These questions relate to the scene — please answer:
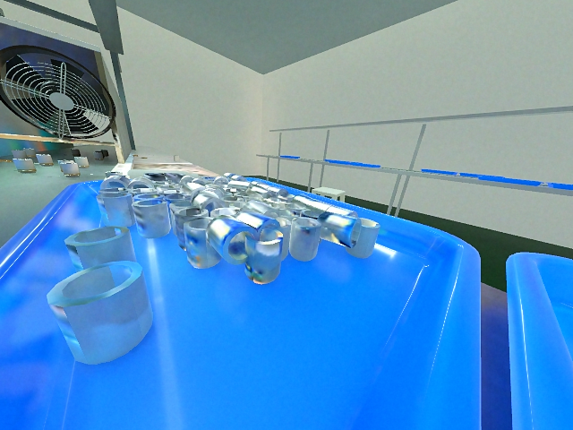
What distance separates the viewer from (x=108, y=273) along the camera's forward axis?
7.4 cm

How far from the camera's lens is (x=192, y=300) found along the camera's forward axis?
9.8cm

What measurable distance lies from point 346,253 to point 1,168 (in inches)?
32.47

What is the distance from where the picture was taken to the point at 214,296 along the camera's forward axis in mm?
102

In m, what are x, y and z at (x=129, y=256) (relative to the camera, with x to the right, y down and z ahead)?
(-0.094, 0.025, 0.102)

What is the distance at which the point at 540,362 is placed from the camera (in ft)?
0.176

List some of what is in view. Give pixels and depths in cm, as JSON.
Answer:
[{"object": "fan", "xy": [46, 90], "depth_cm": 50.8}]

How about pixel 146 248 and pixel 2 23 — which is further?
pixel 2 23

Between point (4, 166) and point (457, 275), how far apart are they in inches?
37.01

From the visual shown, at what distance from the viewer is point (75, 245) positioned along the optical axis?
0.085 meters

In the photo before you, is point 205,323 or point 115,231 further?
point 115,231

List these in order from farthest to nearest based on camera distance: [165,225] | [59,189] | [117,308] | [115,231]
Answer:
1. [59,189]
2. [165,225]
3. [115,231]
4. [117,308]

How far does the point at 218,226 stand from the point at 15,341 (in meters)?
0.078

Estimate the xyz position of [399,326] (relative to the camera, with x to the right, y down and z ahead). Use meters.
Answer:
(0.060, 0.059, 0.091)

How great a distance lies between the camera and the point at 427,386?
0.152 feet

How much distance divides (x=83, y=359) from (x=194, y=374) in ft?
0.130

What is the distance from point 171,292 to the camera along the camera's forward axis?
0.334 feet

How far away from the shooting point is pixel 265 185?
0.241 m
